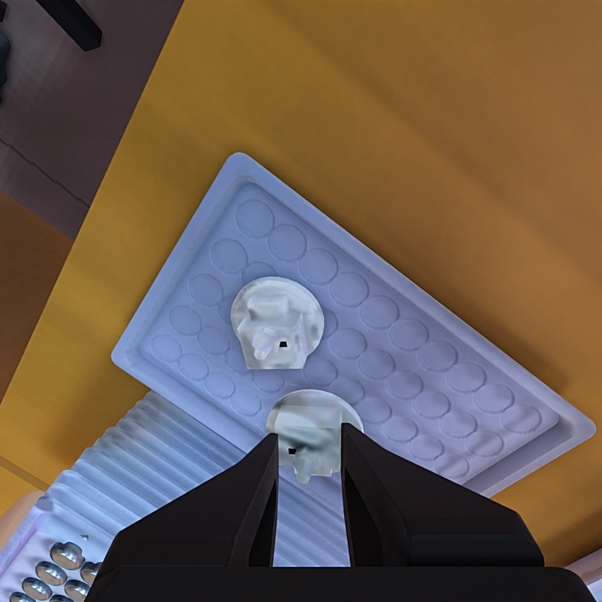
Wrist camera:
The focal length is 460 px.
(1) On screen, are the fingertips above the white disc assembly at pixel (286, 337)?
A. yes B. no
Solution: B.
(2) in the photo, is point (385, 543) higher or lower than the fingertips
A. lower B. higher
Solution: A.
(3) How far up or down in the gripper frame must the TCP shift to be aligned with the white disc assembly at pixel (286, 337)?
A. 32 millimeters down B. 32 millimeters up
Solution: B.
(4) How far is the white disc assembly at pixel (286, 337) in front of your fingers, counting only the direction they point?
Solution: 11 millimeters.
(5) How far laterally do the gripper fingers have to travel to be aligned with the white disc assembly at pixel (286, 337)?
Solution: 7 millimeters to the left.
